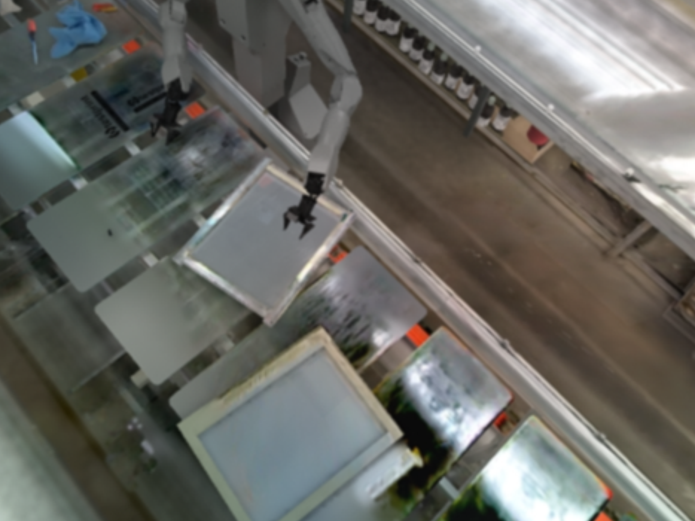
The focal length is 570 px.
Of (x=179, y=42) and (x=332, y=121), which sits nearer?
(x=332, y=121)

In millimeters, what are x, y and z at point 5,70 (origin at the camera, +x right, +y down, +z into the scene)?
(-1519, -842, 2546)

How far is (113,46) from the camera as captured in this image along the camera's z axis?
265.7cm

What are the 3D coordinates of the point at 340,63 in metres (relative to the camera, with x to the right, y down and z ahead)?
(-0.029, -0.770, 2.230)

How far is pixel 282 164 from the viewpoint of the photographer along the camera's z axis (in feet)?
10.186

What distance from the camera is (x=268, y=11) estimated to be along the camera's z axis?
7.559ft

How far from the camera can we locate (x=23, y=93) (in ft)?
8.218

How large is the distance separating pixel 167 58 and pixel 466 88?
1866 mm

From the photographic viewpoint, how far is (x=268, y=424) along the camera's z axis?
2.010m

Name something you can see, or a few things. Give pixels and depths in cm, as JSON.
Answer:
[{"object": "wooden framed screen", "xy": [292, 468], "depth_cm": 195.8}, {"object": "blue cloth", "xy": [67, 40], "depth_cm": 260.5}]

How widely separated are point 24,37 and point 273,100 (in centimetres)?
115.6

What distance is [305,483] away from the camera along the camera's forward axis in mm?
1942

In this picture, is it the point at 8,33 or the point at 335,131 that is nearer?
the point at 335,131

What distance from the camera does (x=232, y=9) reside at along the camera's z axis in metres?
2.251

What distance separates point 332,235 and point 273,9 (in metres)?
0.950

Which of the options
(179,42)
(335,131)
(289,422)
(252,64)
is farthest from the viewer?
(252,64)

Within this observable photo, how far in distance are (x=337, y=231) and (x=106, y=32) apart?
1484 millimetres

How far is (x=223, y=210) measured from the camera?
2327 millimetres
